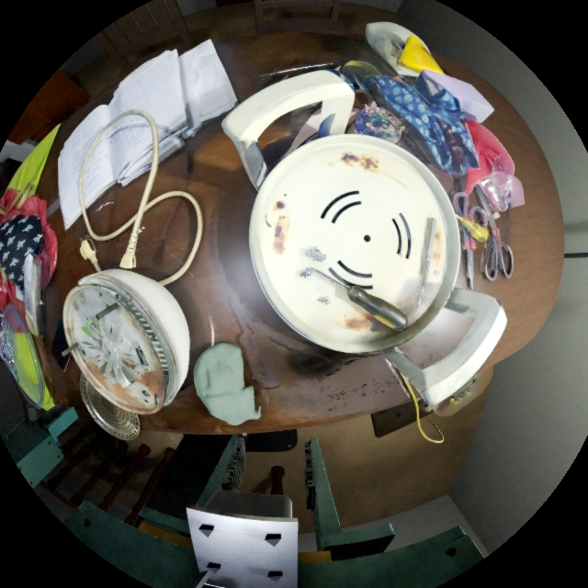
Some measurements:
Could you work out how far sideways the hand needs to shift to line up with the blue patterned fabric at <451, 152>?
Options: 25.5 centimeters to the right | 25.5 centimeters to the left
-> 25.5 centimeters to the right
What's the sideways correction so the jaws line up with the big cream round disc at <299, 227> in cm?
-> 2.0 centimeters to the right.
Up or down from the gripper's aim in the wrist cam: how far to the open notebook at <203, 105>?
Options: 40.3 centimeters down | 40.3 centimeters up
-> 40.3 centimeters up
Move the jaws to point at the loose paper leaves at <125, 179>: how far each way?
Options: 26.6 centimeters to the right, 28.7 centimeters down | 26.6 centimeters to the left, 28.7 centimeters down | 26.6 centimeters to the right, 28.7 centimeters up | 26.6 centimeters to the left, 28.7 centimeters up
-> 26.6 centimeters to the left, 28.7 centimeters up
Work out how much the end effector should move sideways and vertically to point at pixel <330, 193>.
Options: 5.9 centimeters to the left, 22.6 centimeters up | 5.9 centimeters to the right, 22.6 centimeters up | 5.9 centimeters to the right, 22.6 centimeters down | 5.9 centimeters to the left, 22.6 centimeters down
-> 5.9 centimeters to the right, 22.6 centimeters up
What's the approach-axis offset to the big cream round disc at <299, 227> from the fingertips?
Options: 8.8 centimeters | 15.2 centimeters
-> 15.2 centimeters
To get the tool pointing straight at pixel <438, 195>, which way do I go and by how much?
Options: 22.3 centimeters to the right, 24.2 centimeters up | 22.3 centimeters to the left, 24.2 centimeters up | 22.3 centimeters to the left, 24.2 centimeters down | 22.3 centimeters to the right, 24.2 centimeters down
-> 22.3 centimeters to the right, 24.2 centimeters up
Sideways distance, fingertips to the open notebook at <203, 105>?
Options: 13.3 centimeters to the right | 13.3 centimeters to the left
-> 13.3 centimeters to the left
